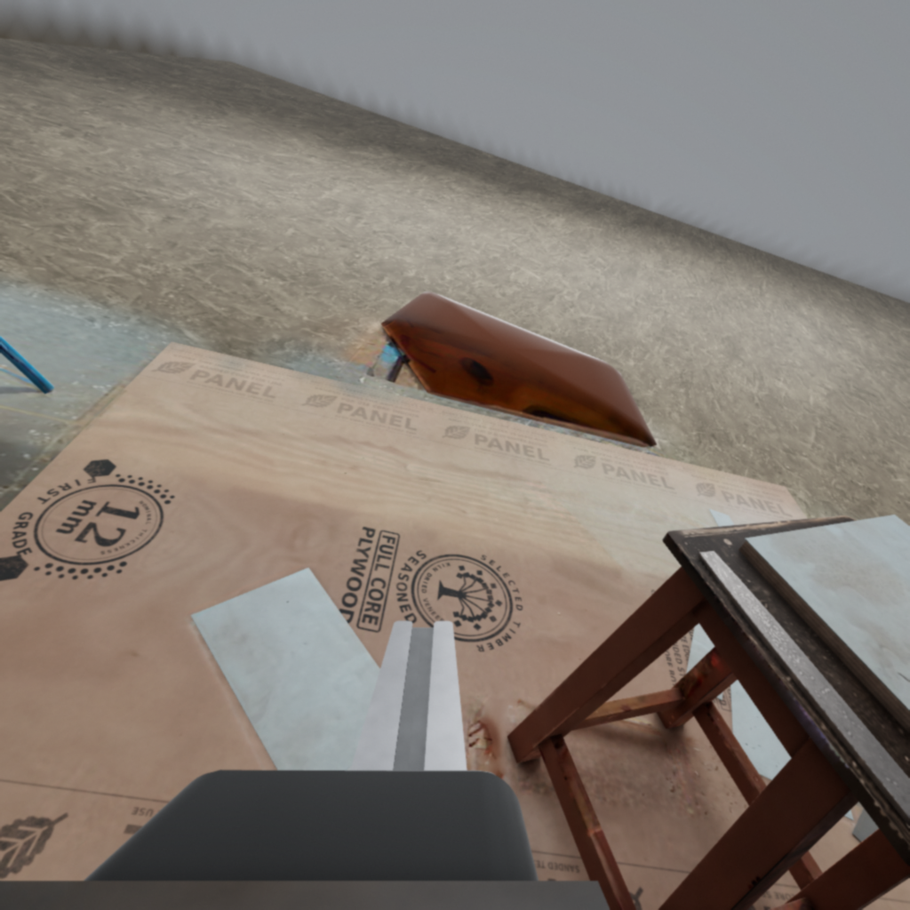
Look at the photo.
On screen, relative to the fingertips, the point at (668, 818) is lower.
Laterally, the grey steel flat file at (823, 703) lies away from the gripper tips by 29 centimeters right.
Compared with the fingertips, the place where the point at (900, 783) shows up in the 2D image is lower.
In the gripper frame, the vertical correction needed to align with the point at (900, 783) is 24 centimeters down.
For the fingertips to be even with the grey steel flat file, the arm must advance 24 centimeters.
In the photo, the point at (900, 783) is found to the right of the gripper.
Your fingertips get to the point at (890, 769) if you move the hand 32 centimeters right, 24 centimeters down and 20 centimeters forward.
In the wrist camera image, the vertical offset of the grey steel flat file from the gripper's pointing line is 21 centimeters down.
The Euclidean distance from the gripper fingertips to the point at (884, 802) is 43 centimeters.
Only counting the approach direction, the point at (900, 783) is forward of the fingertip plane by 20 centimeters.
